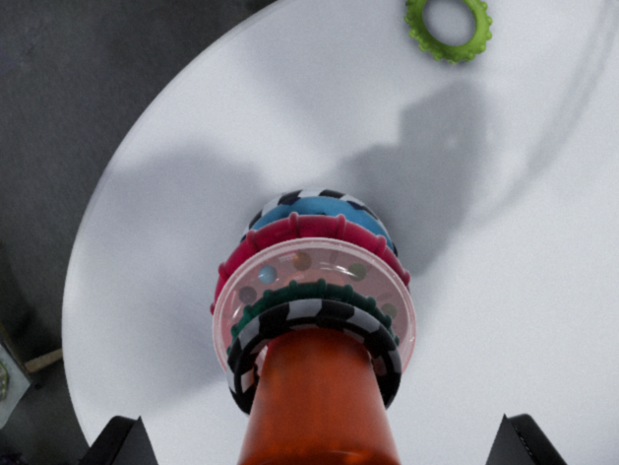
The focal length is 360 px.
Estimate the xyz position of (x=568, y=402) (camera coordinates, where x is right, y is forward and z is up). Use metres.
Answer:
(0.273, 0.292, -0.193)

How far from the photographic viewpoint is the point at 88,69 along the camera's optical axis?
120.5 cm

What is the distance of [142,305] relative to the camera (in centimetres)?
26.7

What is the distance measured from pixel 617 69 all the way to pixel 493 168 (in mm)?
172

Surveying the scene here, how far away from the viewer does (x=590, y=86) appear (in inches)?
8.76

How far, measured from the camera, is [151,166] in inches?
9.54

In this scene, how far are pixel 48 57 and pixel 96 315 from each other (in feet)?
5.187

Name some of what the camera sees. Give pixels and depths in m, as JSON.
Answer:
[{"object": "ring holder", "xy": [333, 421], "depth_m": 0.073}]

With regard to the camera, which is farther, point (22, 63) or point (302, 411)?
point (22, 63)

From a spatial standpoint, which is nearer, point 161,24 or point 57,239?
point 161,24

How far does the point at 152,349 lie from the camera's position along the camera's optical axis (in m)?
0.276

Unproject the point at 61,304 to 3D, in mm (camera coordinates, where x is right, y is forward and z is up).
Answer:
(-1186, 1447, -385)

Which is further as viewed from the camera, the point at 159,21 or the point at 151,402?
the point at 159,21

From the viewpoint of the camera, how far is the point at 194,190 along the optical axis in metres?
0.246

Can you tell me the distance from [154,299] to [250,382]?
180mm

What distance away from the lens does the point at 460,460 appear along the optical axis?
0.305 metres

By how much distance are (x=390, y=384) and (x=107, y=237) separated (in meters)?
0.236

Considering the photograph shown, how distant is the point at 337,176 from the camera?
243 mm
